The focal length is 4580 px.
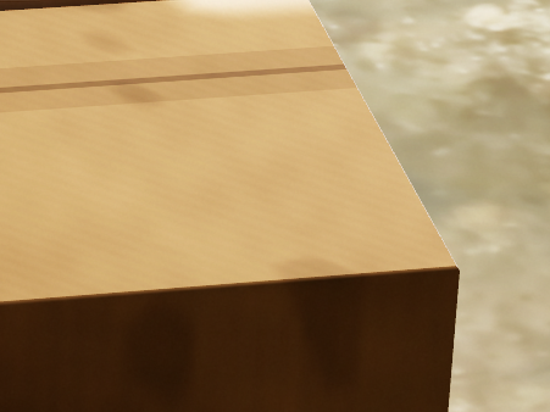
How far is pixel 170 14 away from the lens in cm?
243.8

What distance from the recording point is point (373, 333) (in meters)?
2.223

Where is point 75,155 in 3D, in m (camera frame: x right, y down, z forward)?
(-0.100, -0.025, 2.294)

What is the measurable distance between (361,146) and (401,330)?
5.14 inches

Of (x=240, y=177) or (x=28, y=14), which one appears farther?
(x=28, y=14)

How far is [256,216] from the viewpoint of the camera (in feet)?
7.380

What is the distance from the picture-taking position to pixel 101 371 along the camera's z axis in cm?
219.5

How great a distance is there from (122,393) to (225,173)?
0.467ft

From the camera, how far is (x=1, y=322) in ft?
7.114

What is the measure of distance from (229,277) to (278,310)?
0.029 m

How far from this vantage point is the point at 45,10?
95.83 inches

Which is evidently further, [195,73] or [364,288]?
[195,73]

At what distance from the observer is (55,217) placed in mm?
2238

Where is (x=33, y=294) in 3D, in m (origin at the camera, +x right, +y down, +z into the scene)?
(-0.114, 0.042, 2.172)

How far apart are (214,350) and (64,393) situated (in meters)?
0.075

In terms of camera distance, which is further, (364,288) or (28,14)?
(28,14)

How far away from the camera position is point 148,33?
2416 mm

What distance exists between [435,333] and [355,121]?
157mm

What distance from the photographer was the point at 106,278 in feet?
7.180

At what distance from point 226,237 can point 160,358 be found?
73 mm

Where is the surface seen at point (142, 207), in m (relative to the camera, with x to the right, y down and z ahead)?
(-0.065, 0.001, 2.251)
